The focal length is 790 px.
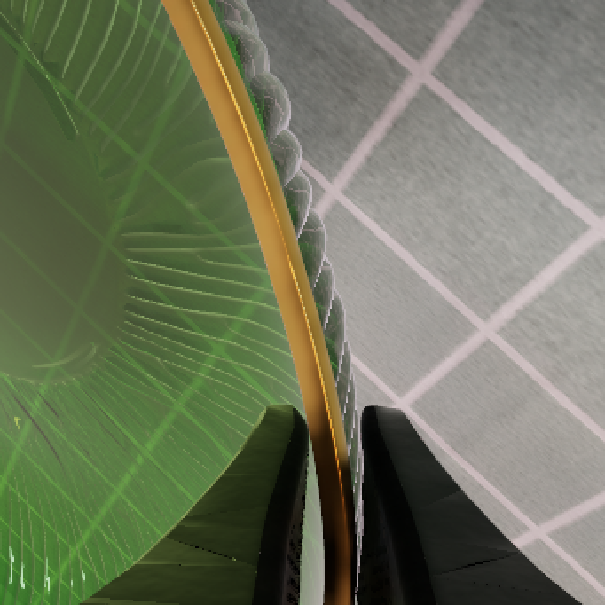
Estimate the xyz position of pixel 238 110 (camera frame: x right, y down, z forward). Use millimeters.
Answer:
(-5, -16, 66)

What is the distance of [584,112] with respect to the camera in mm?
142

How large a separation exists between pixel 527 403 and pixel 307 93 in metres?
0.088

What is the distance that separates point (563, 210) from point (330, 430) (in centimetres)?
9.4

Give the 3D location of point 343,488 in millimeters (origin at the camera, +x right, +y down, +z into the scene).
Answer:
(4, 19, 84)

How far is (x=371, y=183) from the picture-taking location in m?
0.178

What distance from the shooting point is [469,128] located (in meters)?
0.157

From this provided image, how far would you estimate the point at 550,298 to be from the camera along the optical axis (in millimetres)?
168

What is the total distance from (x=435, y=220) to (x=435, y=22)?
44mm

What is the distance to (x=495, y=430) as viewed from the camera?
19.8 centimetres

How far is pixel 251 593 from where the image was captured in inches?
2.70

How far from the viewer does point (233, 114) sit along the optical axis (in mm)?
67

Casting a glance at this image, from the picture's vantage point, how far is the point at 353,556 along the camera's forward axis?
90 millimetres

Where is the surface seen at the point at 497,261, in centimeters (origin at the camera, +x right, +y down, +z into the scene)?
(4.2, -0.9, 17.0)

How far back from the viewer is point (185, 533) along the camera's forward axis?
0.080m

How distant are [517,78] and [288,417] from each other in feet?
0.265

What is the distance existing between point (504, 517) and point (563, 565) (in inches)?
0.73

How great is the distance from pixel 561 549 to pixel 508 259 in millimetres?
84
